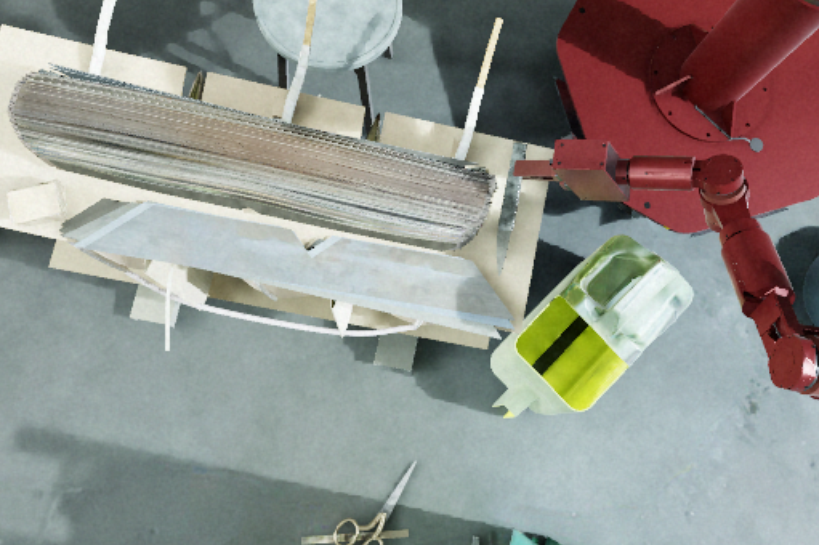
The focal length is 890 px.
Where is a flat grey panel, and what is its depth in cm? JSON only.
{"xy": [205, 234], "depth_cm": 122.4}
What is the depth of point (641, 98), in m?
1.755
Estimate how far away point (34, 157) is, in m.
1.225
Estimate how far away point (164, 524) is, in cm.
168.1
